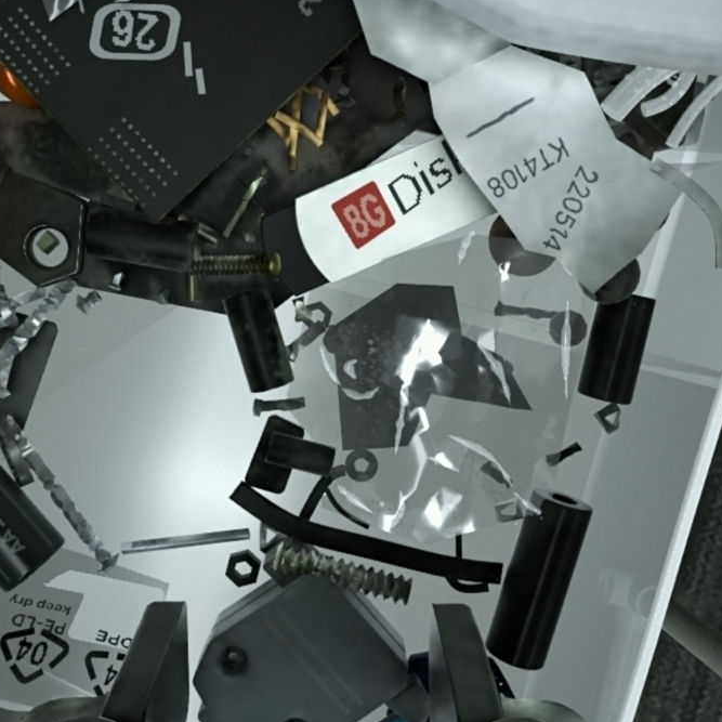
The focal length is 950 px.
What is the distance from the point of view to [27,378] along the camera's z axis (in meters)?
0.180

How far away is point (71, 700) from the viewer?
0.140 meters

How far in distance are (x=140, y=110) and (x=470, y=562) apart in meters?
0.103

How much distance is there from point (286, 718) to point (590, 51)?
12.6 cm

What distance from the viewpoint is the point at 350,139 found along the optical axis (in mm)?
174

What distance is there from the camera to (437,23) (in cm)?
14.7

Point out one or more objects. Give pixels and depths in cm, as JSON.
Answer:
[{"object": "grey serial plug", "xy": [278, 648], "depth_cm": 17.4}, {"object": "paper slip", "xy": [559, 122], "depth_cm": 14.8}, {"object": "black bent strip", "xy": [272, 512], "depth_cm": 17.9}, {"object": "usb stick", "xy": [342, 219], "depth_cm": 16.8}, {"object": "black plate", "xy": [44, 205], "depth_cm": 17.3}]

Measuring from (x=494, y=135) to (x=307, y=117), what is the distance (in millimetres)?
39

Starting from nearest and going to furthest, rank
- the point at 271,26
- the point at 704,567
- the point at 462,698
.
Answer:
the point at 462,698, the point at 271,26, the point at 704,567

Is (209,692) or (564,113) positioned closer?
(564,113)

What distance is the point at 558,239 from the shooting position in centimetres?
15.7

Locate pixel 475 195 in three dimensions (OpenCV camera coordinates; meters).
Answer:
(0.020, -0.029, 0.168)

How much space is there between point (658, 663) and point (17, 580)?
1075 millimetres

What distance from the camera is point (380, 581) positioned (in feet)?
0.572

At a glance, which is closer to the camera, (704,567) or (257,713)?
(257,713)

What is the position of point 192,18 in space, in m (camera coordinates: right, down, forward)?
(-0.029, -0.059, 0.161)

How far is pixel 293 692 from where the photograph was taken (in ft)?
0.576

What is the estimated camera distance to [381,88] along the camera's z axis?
0.567 feet
